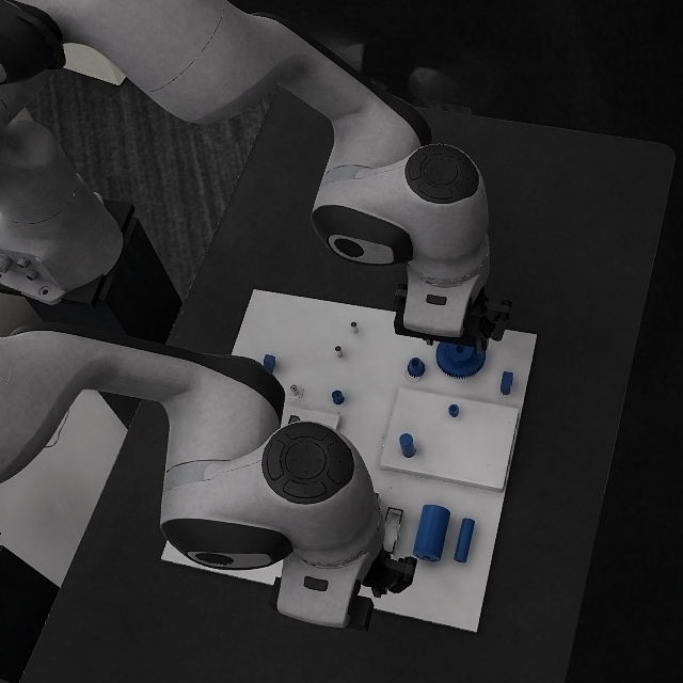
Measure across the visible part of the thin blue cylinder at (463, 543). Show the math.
Physical span ≈ 5.1 cm
Edges: (459, 562), (469, 518)
Span in pixels = √((469 − 459)² + (562 − 518)²) = 45 px
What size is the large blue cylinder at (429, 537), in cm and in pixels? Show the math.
Physical span ≈ 6.3 cm
Edges: (425, 560), (437, 505)
Span in pixels = √((437 − 425)² + (560 − 505)²) = 56 px
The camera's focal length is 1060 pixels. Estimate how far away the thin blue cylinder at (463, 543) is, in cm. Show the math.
Distance from the camera = focal length × physical span / span in pixels = 1060 × 5.1 / 45 = 120.1 cm
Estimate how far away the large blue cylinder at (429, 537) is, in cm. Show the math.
Distance from the camera = focal length × physical span / span in pixels = 1060 × 6.3 / 56 = 119.2 cm
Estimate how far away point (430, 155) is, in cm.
101.9
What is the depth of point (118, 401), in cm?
182.3
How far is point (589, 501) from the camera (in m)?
1.24
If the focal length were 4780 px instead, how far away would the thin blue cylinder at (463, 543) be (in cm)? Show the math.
Distance from the camera = focal length × physical span / span in pixels = 4780 × 5.1 / 45 = 541.7 cm
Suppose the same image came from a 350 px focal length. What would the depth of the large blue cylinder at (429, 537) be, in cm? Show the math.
Distance from the camera = focal length × physical span / span in pixels = 350 × 6.3 / 56 = 39.4 cm
